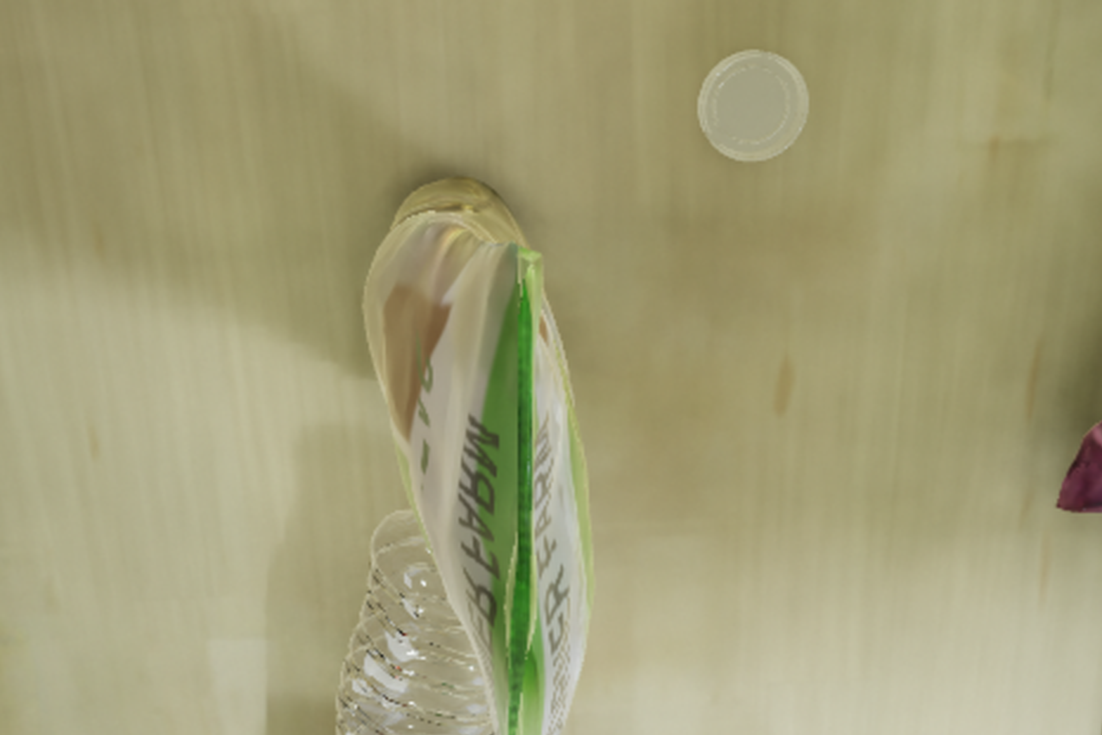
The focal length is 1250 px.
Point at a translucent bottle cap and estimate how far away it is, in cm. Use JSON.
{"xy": [739, 114], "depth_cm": 35.0}
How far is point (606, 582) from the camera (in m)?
0.406
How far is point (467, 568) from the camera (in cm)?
22.4
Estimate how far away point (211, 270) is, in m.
0.367
